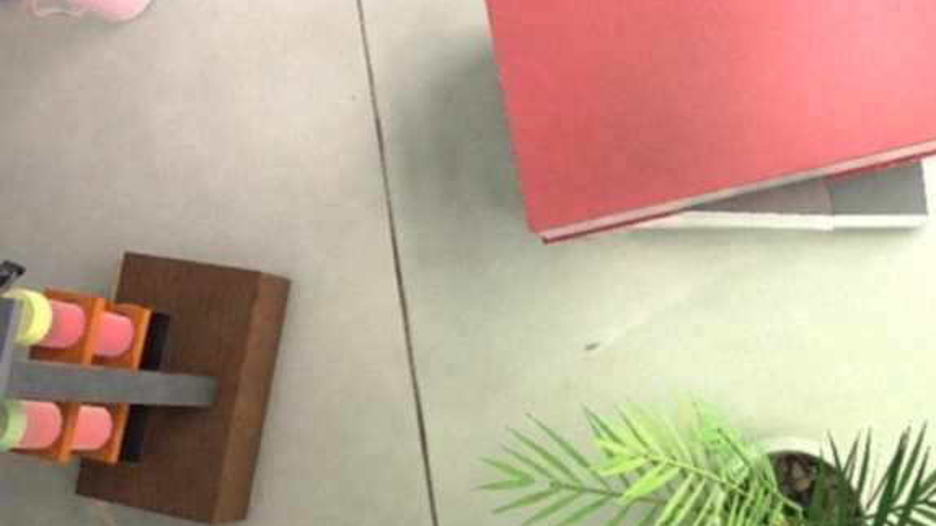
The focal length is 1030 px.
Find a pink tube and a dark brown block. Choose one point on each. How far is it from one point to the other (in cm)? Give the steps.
Pink tube: at (64, 324), depth ~ 61.7 cm
Dark brown block: at (183, 315), depth ~ 74.1 cm
Difference in the image plane ~ 3.1 cm
Depth difference = 74.1 - 61.7 = 12.4 cm
Total distance = sqrt(difference in the image plane**2 + depth difference**2) = sqrt(3.1**2 + 12.4**2) = 12.8 cm
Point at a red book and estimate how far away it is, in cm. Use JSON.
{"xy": [897, 77], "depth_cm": 57.8}
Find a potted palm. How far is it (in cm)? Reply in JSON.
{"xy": [803, 490], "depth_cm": 58.6}
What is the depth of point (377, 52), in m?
0.783
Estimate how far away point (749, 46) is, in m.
0.604
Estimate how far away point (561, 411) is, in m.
0.705
